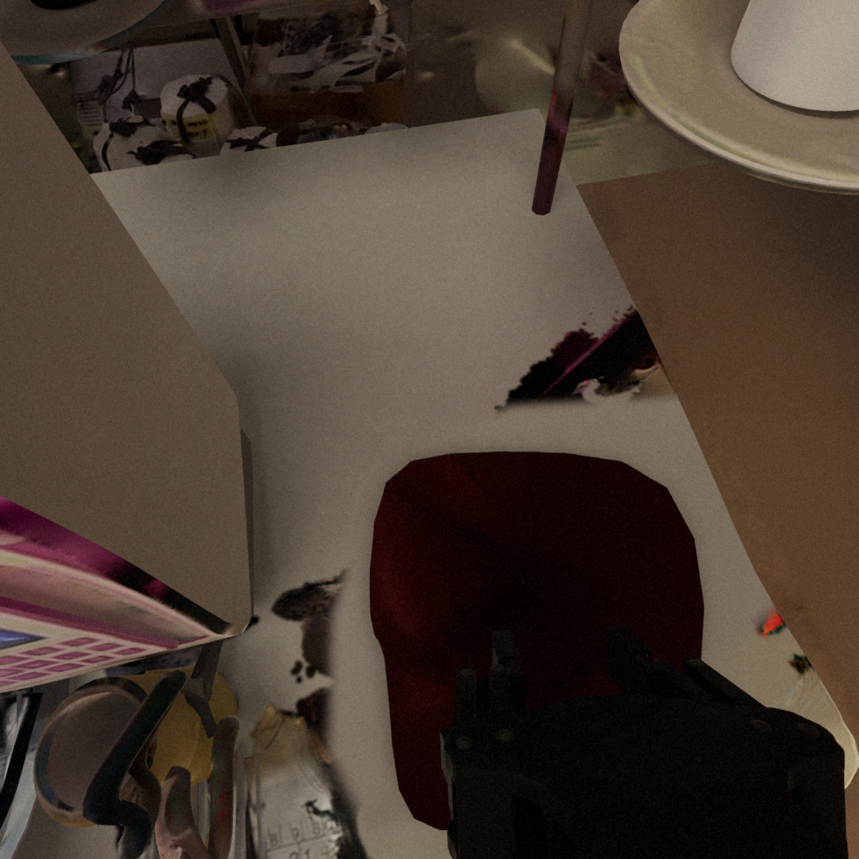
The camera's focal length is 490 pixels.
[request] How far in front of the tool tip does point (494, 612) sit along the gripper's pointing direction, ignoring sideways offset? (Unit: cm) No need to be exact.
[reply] About 7 cm.
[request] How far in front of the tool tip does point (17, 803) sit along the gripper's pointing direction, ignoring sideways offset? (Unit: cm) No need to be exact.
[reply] About 3 cm.
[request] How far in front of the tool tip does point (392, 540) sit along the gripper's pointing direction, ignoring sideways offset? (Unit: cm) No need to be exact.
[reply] About 10 cm.
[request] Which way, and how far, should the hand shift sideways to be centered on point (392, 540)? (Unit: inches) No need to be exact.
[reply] Left: 3 in.
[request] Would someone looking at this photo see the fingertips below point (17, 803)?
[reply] No.
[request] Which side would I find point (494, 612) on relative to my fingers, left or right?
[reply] Left.
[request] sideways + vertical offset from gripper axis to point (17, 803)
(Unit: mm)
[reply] Left: 229 mm and down: 81 mm.
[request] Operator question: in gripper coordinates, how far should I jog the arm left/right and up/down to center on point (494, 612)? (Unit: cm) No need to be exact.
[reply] Left: 2 cm and down: 1 cm.
